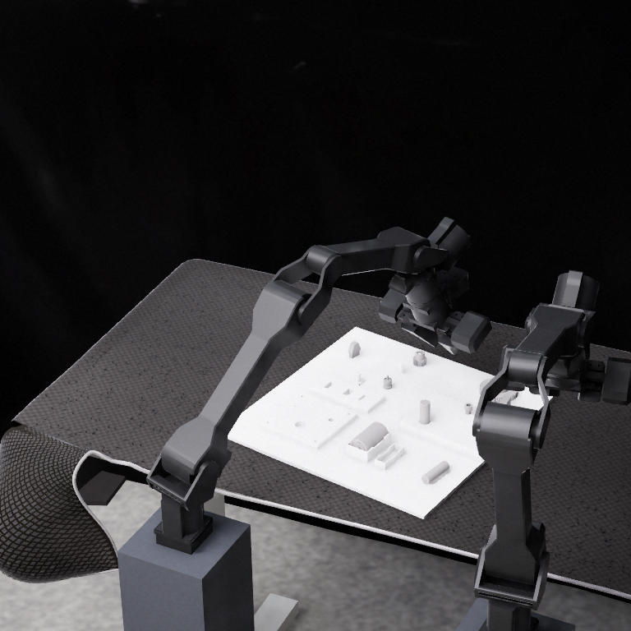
- the spot at (236, 280) compared to the large grey cylinder seen at (375, 428), nearer: the large grey cylinder seen at (375, 428)
- the spot at (501, 361) to the large grey cylinder seen at (375, 428) straight line: 30 cm
- the spot at (209, 619) depth: 260 cm
- depth of the spot at (616, 585): 252 cm
- sensor-to-spot at (366, 390) distance: 292 cm
